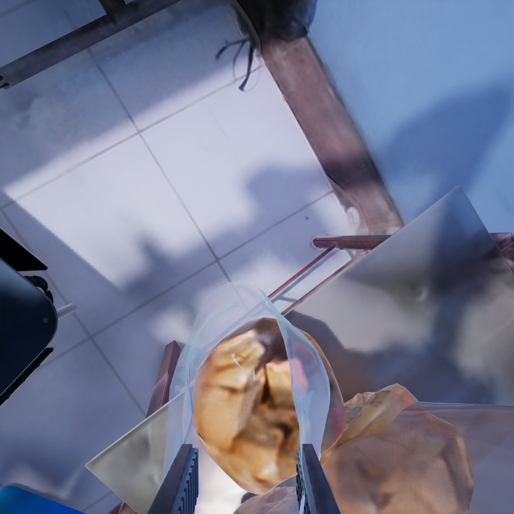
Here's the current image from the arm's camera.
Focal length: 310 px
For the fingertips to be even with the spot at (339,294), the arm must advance 18.6 cm.
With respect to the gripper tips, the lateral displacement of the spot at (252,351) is 0.1 cm right.
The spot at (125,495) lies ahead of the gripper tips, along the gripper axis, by 15.2 cm.
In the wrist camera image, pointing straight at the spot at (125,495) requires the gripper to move down.
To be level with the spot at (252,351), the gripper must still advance 9.5 cm.
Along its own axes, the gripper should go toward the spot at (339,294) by 9.1 cm right and 5.0 cm up.
